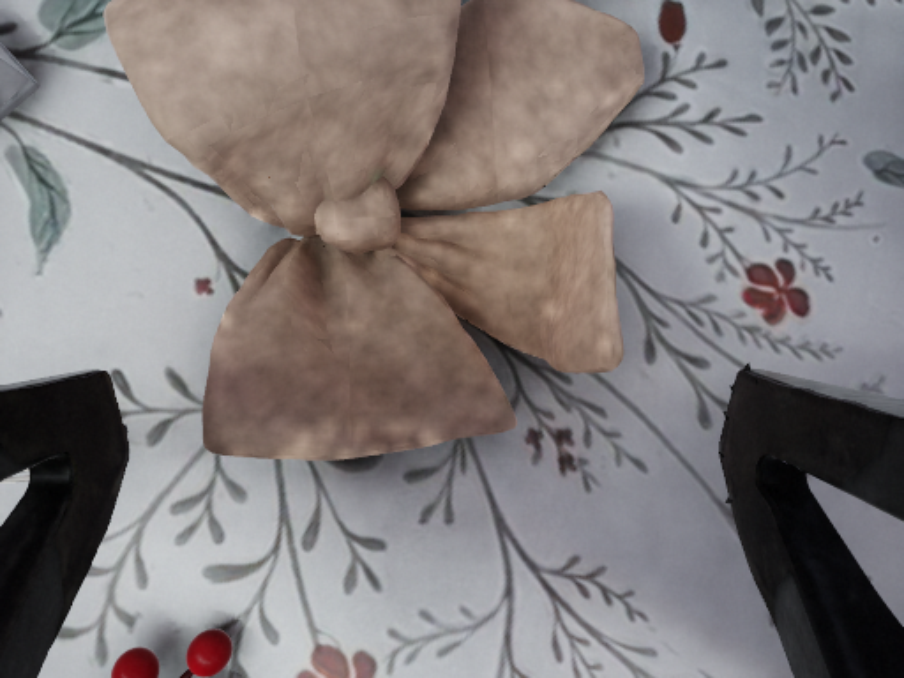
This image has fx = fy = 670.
The approach depth from the fingertips to the red berry sprig seen at (207, 643) is about 0.6 cm.
Reaching the beige fabric bow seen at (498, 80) means the fingers travel 1.3 cm right, 4.3 cm up and 5.4 cm forward.
In the left-right direction, the red berry sprig seen at (207, 643) is displaced from the claw by 4.3 cm left.
The three-part move needed to put the fingertips on the point at (136, 461) is 6.0 cm left, 2.8 cm down and 2.8 cm forward.
The gripper's vertical error to the red berry sprig seen at (207, 643), expressed in its own frame, is 5.4 cm down.
The point at (693, 615) lies roughly 8.1 cm from the fingertips.
The side of the gripper that the point at (131, 414) is on is the left.
